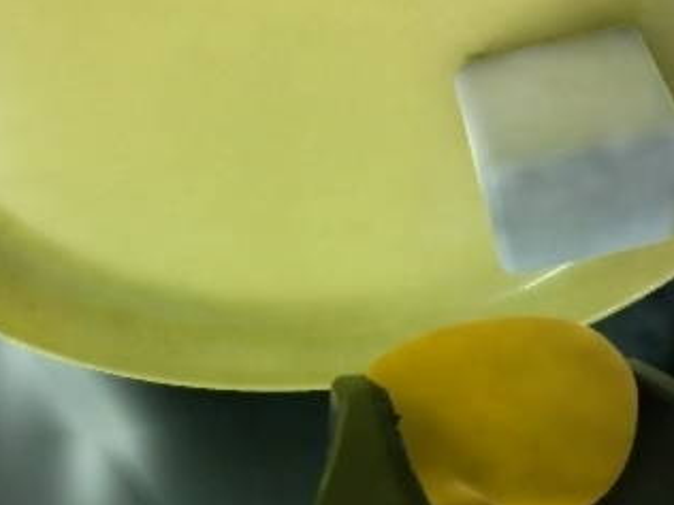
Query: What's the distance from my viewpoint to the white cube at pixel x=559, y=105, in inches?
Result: It's roughly 5.2 inches from the lens.
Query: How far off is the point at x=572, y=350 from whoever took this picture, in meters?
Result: The point at x=572, y=350 sits about 0.105 meters away.
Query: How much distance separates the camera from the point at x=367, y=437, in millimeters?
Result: About 96 millimeters from the camera.
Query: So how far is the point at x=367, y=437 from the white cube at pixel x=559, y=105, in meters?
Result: Straight line: 0.067 meters.
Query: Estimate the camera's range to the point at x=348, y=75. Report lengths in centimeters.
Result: I'd estimate 14.6 centimeters.
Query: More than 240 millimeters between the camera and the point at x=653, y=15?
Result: no
